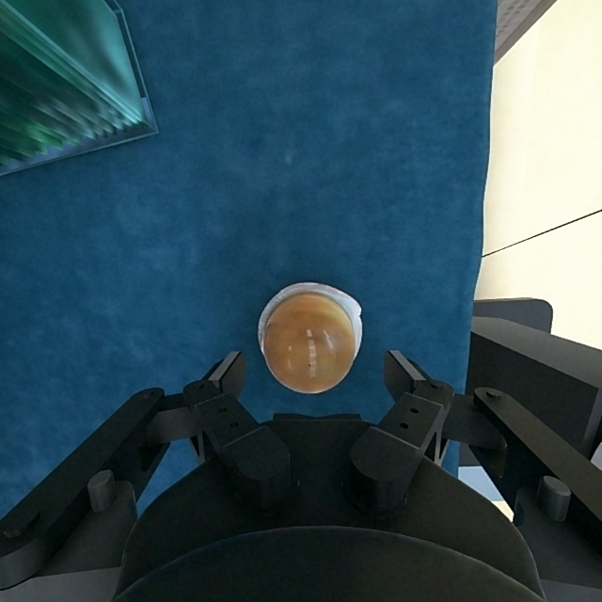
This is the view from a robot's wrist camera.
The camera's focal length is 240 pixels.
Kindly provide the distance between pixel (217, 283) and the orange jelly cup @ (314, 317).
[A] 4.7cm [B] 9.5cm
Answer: B
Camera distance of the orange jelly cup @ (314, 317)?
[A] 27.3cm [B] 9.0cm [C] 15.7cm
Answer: C
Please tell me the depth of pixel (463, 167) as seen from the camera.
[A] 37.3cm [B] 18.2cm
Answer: B
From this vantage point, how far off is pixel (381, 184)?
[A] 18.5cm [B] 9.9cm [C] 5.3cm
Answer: A
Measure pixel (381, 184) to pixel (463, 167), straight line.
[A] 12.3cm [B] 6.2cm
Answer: B
